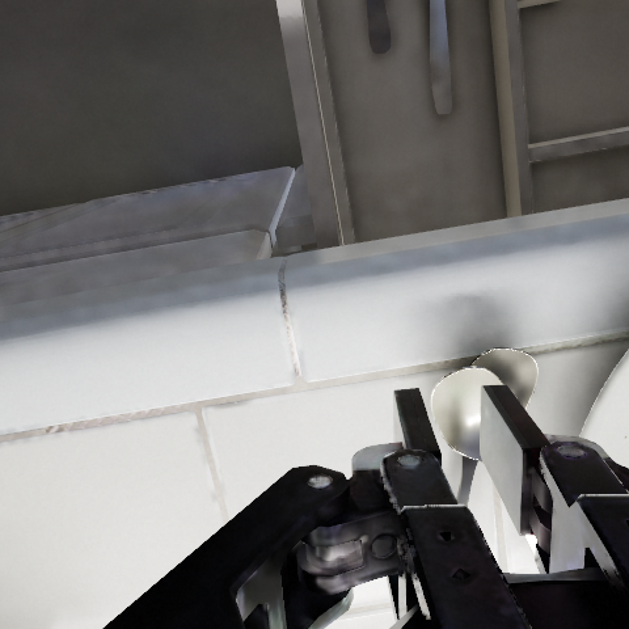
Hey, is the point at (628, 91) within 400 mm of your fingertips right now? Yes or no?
Yes
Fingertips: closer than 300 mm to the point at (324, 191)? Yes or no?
Yes
